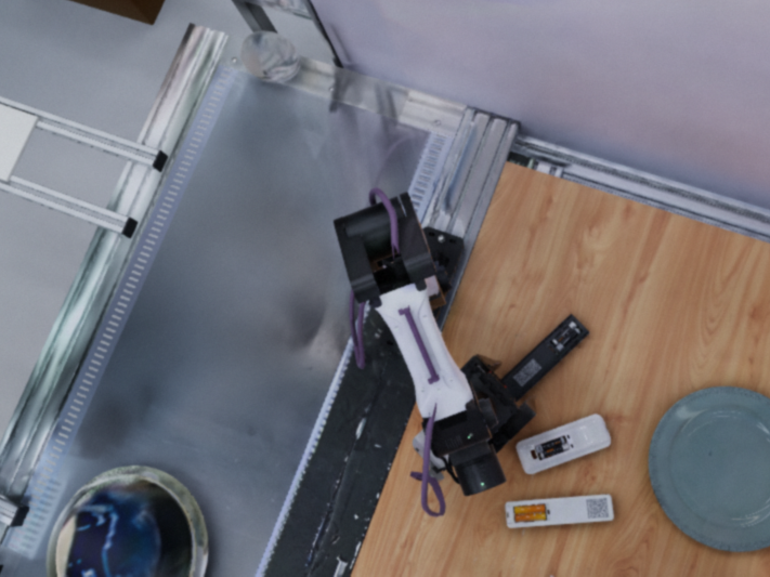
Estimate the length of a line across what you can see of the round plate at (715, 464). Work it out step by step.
True size ~ 22.3 cm
Edge pixels: (732, 386), (732, 552)
Apparent size = 552 - 386 = 166 px
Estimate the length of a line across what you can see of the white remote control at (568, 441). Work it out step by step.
True size ~ 13.2 cm
Edge pixels: (519, 459), (606, 428)
Apparent size = sqrt((606 - 519)**2 + (459 - 428)**2) = 92 px
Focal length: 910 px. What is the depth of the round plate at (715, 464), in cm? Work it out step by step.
Depth = focal length * true size / apparent size = 910 * 22.3 / 166 = 122.2 cm
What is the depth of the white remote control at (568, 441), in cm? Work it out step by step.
Depth = focal length * true size / apparent size = 910 * 13.2 / 92 = 130.6 cm
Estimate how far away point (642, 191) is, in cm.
144.1
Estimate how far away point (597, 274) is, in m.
1.375
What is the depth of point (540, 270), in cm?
139.0
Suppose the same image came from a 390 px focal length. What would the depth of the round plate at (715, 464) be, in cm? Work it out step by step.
Depth = focal length * true size / apparent size = 390 * 22.3 / 166 = 52.4 cm
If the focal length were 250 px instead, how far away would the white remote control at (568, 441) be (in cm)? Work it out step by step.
Depth = focal length * true size / apparent size = 250 * 13.2 / 92 = 35.9 cm
